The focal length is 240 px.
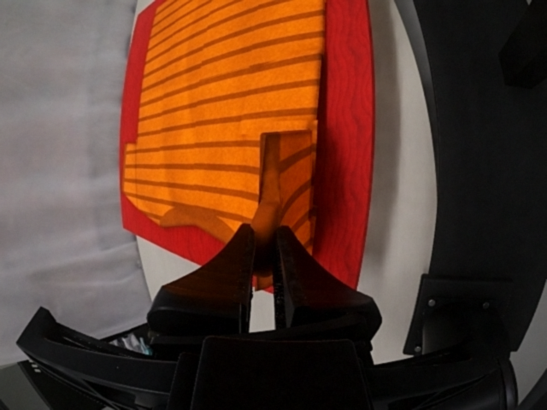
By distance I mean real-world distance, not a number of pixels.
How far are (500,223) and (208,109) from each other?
0.363 meters

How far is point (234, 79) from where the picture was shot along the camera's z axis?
22.9 cm

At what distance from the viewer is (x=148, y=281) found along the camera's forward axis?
0.615 meters

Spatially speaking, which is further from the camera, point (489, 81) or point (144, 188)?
point (144, 188)

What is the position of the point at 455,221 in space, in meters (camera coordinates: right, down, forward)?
(0.202, 0.019, 0.212)

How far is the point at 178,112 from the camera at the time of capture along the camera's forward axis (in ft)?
0.933

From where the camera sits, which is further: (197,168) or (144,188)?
(144,188)

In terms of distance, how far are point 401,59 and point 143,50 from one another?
1.412 feet

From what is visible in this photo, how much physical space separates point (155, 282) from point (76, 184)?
0.343 meters

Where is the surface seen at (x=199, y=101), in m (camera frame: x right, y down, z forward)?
(-0.090, -0.126, 0.261)

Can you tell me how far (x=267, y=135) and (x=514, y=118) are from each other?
0.911 feet

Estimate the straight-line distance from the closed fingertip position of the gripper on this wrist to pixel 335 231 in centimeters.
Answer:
9.8

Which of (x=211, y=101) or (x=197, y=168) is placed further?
(x=197, y=168)

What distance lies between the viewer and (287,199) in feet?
0.461

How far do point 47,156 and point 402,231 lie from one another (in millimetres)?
734

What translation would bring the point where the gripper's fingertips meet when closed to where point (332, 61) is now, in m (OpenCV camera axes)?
(0.056, -0.144, 0.056)

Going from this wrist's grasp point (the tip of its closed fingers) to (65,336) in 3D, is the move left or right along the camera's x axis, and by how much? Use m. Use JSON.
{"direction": "left", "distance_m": 0.067}

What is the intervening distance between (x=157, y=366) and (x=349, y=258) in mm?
187

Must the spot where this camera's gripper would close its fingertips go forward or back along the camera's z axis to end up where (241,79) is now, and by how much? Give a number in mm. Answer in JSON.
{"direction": "forward", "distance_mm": 101}

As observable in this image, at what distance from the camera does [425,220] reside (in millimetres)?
242

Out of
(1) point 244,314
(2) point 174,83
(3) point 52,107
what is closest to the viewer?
(1) point 244,314

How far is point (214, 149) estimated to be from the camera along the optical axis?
25.6cm

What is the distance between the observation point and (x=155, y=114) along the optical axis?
31.5 centimetres

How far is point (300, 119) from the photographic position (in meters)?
0.186

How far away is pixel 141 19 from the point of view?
0.339 meters

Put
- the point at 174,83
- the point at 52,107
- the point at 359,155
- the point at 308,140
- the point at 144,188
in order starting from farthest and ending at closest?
the point at 52,107 > the point at 144,188 > the point at 174,83 > the point at 359,155 > the point at 308,140

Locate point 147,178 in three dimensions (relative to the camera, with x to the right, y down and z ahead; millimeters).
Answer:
(-202, -43, 343)
